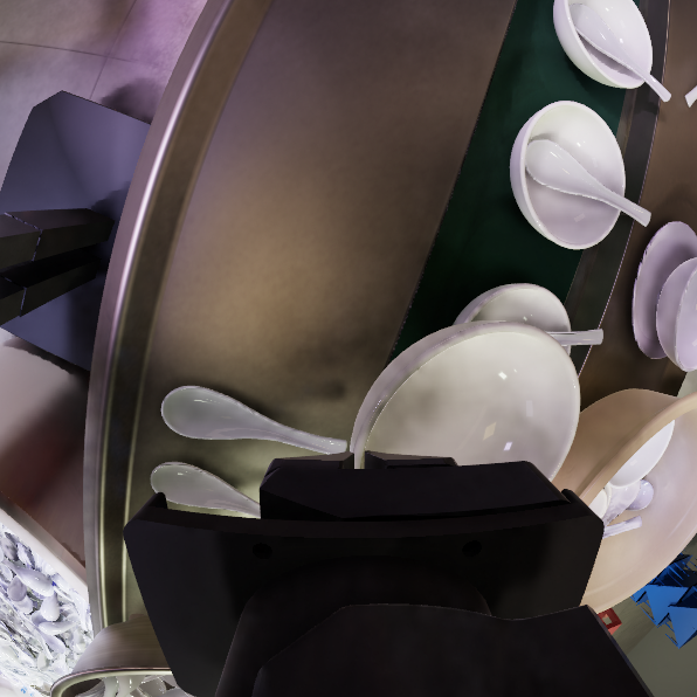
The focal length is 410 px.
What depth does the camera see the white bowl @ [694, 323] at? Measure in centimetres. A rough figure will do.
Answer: 33 cm
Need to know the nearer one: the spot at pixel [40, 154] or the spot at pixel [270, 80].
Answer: the spot at pixel [270, 80]
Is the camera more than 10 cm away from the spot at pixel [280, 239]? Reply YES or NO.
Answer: YES
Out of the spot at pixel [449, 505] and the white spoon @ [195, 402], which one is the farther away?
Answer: the white spoon @ [195, 402]
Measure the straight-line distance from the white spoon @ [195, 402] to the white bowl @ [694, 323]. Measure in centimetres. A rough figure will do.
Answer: 49 cm
